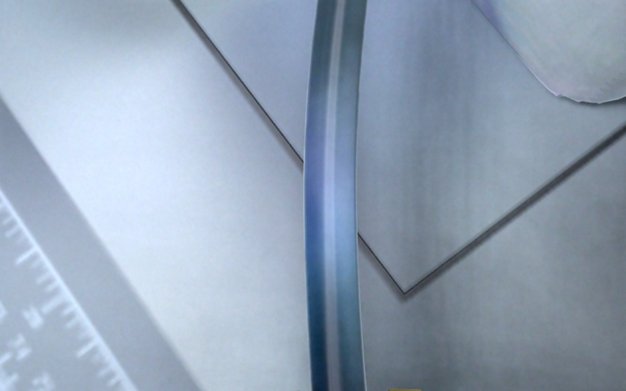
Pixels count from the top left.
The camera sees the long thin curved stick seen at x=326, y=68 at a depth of 0.100 m.
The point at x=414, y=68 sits 0.158 m from the camera.
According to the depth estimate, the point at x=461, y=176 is 0.155 m from the camera.
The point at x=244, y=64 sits 0.161 m from the camera.
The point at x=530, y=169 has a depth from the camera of 0.154 m.
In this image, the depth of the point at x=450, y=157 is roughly 0.155 m.
